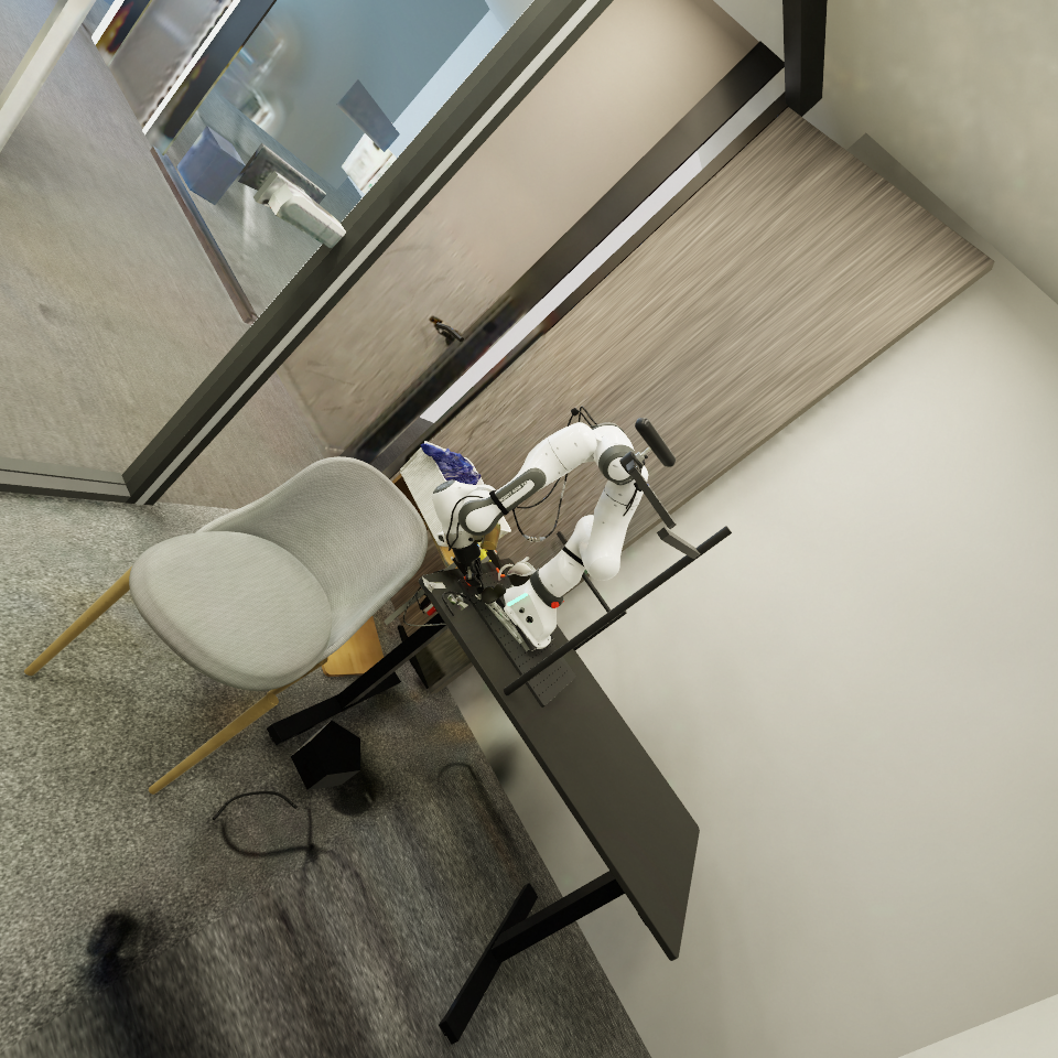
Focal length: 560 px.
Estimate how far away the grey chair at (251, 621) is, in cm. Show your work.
Actual size ≈ 46.1 cm
Edges: (170, 539), (305, 675)
Size in pixels = √((305 − 170)² + (675 − 539)²) = 192 px
Distance = focal length × actual size ÷ size in pixels = 560 × 46.1 ÷ 192 = 134.5 cm
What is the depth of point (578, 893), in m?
1.78
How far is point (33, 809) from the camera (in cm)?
122.4
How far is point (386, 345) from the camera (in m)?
2.90
